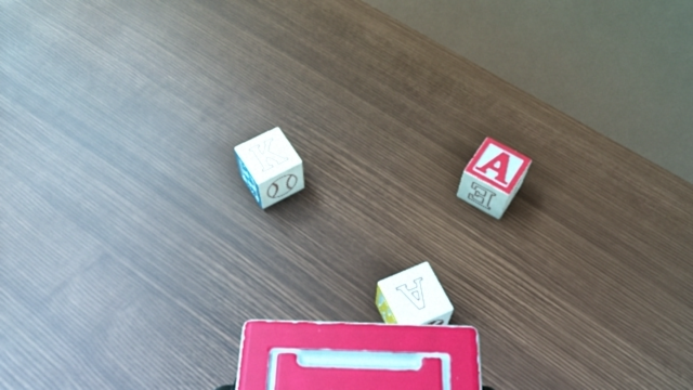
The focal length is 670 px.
Measure the sideways offset of the white block at x=280, y=169 from the jaws. In the left-right direction, the white block at x=280, y=169 is displaced from the claw by 4.5 cm left.
If the hand keeps moving straight where it points, how far until the fingertips are level with the white block at x=280, y=169? Along the gripper's pointing direction, the white block at x=280, y=169 lies ahead of the fingertips by 28.6 cm.
